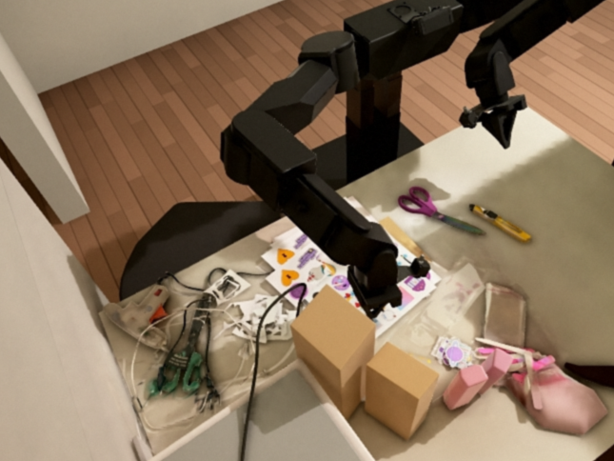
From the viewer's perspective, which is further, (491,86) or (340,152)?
(340,152)

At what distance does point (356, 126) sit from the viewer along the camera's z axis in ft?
5.000

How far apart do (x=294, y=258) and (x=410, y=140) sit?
104.7 cm

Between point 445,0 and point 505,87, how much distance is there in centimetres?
31.4

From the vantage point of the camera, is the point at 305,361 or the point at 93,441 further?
the point at 305,361

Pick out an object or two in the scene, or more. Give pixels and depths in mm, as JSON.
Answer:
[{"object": "blotchy white sheet", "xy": [446, 293], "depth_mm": 1030}]

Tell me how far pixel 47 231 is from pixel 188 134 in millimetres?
1515

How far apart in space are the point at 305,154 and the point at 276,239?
0.313 m

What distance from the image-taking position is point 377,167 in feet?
5.713

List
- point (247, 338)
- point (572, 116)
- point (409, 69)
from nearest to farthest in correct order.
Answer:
point (247, 338)
point (572, 116)
point (409, 69)

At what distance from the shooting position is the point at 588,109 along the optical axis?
2.349 m

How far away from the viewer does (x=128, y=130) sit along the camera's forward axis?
98.31 inches

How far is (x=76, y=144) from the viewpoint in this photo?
2.466 meters

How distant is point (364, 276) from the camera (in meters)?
0.876

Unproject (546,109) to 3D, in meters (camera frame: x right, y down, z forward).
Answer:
(1.102, -0.558, 2.370)

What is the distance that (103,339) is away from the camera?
99.1cm

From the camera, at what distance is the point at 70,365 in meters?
0.685

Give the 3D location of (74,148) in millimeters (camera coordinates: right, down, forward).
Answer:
(-1089, -387, 2451)
